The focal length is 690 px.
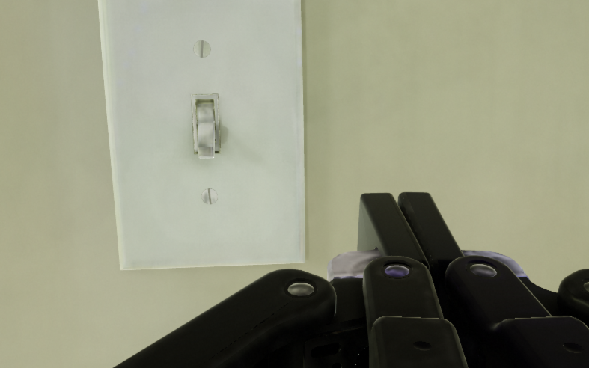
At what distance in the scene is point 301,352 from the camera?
0.12 metres

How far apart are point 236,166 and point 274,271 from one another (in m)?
0.17

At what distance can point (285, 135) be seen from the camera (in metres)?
0.28

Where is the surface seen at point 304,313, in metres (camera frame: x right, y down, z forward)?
(0.002, 0.021, 0.111)

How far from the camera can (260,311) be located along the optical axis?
110mm

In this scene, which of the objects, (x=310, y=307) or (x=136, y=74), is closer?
(x=310, y=307)

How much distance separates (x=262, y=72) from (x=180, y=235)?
7.6 centimetres

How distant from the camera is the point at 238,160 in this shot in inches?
11.23

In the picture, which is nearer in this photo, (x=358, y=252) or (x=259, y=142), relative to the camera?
(x=358, y=252)

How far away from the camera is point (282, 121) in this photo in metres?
0.28

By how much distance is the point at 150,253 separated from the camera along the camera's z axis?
28.9 cm

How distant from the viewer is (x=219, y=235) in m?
0.29

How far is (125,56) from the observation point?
27.2cm

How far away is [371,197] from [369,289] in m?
0.05

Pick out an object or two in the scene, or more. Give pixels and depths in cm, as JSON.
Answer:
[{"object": "light switch plate", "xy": [221, 55], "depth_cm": 27.6}, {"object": "light switch toggle", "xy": [203, 120], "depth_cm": 28.0}]

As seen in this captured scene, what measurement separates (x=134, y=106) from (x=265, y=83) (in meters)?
0.05

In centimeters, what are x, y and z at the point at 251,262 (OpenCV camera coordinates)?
(-1.8, 3.3, 29.3)
